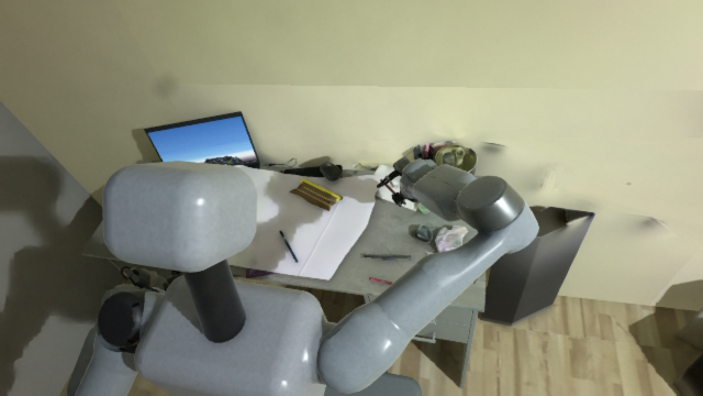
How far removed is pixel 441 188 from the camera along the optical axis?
2.951ft

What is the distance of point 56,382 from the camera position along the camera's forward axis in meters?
2.139

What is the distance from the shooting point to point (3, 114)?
1803 mm

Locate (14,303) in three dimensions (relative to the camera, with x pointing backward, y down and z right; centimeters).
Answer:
(-190.5, 45.2, -144.9)

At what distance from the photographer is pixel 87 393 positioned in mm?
816

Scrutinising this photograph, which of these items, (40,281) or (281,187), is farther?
(40,281)

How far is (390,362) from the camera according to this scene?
27.39 inches

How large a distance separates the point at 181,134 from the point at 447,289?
122.8 cm

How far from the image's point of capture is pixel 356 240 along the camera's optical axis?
4.633 feet

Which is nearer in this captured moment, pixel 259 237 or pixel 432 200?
pixel 432 200

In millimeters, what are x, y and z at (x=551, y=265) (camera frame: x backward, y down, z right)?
(-1703, 260, 771)

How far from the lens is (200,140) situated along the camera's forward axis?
5.304 ft

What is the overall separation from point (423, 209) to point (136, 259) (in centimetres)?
105.3

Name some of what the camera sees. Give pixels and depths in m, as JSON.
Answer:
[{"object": "brown grooved slab", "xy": [330, 197], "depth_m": 1.545}, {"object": "drawer", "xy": [439, 328], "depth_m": 1.459}]

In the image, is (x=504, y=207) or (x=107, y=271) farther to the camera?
(x=107, y=271)

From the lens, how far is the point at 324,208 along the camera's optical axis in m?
1.519

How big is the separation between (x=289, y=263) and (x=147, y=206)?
0.952 meters

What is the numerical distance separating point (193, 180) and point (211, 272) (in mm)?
177
